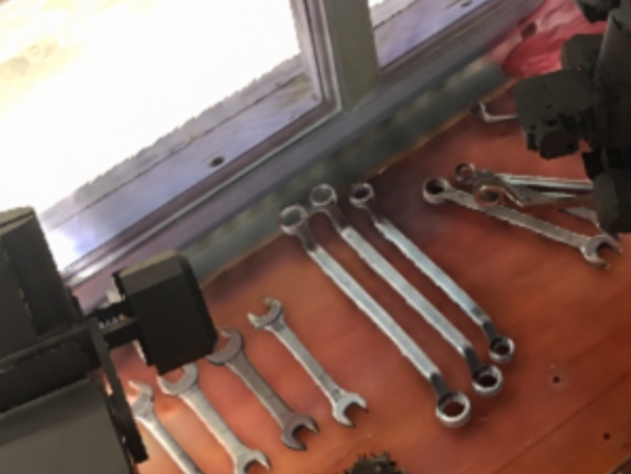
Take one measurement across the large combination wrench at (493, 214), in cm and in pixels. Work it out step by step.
Actual size: about 15.6 cm
Edges: (421, 189), (598, 250)
Size in pixels = sqrt((598 - 421)^2 + (250 - 189)^2) = 187 px
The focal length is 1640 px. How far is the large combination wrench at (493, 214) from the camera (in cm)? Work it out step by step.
Depth = focal length * actual size / size in pixels = 1640 * 15.6 / 187 = 136.8 cm
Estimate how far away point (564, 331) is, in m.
1.275
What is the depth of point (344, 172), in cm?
141.9
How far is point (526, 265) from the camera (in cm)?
131.9
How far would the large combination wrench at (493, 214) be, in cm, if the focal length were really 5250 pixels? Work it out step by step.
Depth = focal length * actual size / size in pixels = 5250 * 15.6 / 187 = 438.0 cm
